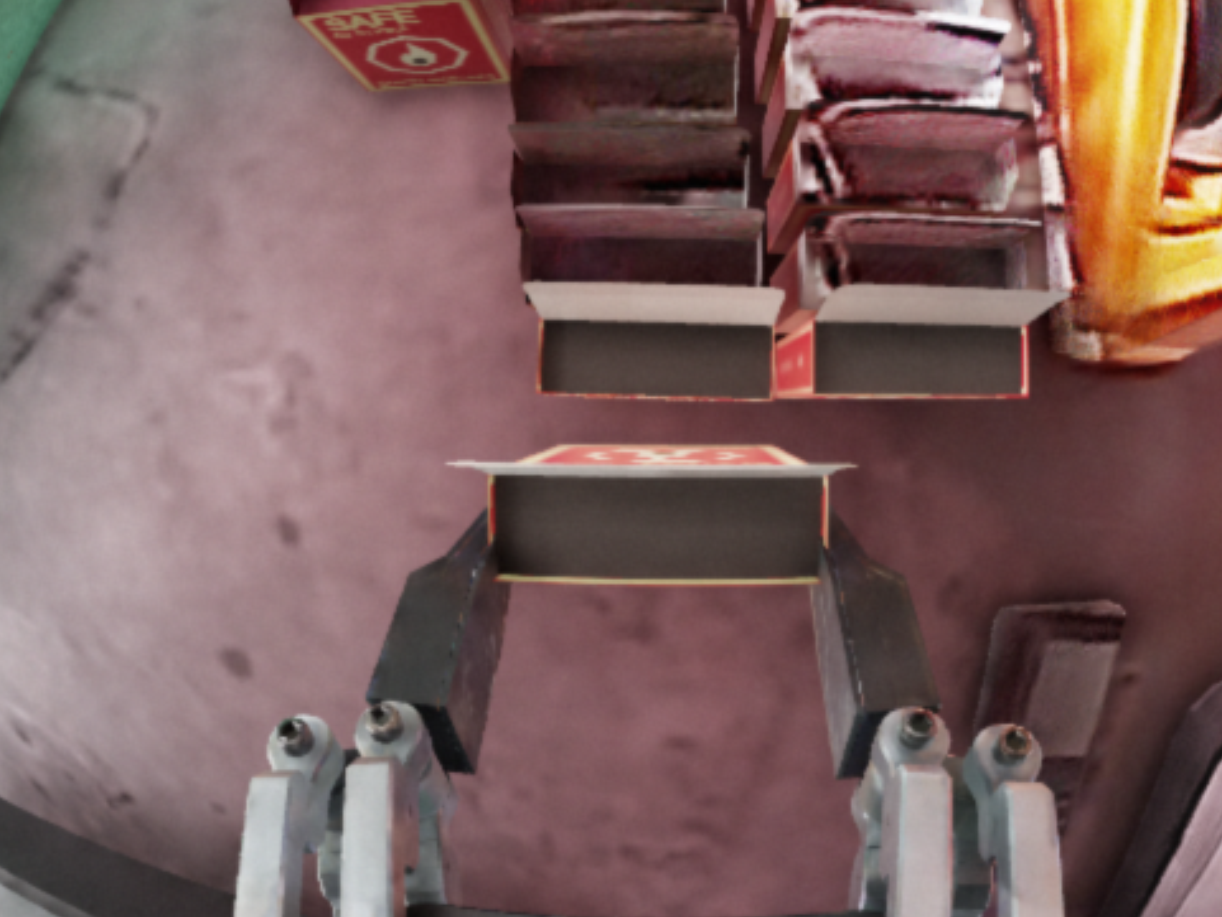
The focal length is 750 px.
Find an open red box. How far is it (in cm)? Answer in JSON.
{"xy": [743, 529], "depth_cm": 12.7}
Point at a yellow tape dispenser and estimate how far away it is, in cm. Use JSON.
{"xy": [1134, 44], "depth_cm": 18.0}
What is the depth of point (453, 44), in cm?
22.9
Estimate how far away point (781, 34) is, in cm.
20.8
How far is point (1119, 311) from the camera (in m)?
0.206
